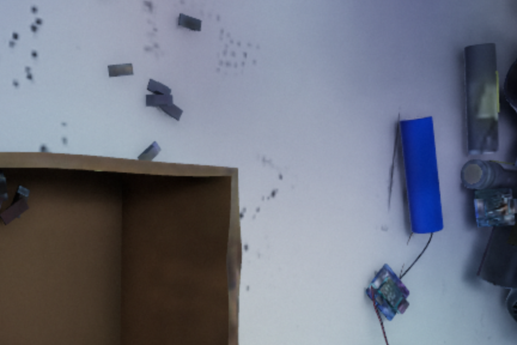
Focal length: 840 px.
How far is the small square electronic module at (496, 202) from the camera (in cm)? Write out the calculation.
Actual span ≈ 2.4 cm
Edge pixels: (495, 189), (498, 226)
Span in the image = √((498 − 495)² + (226 − 189)²) = 37 px
Distance from the camera = focal length × actual span / span in the image = 840 × 2.4 / 37 = 54.5 cm
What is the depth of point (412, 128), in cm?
49.1
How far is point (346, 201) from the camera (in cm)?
48.1
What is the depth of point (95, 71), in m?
0.379
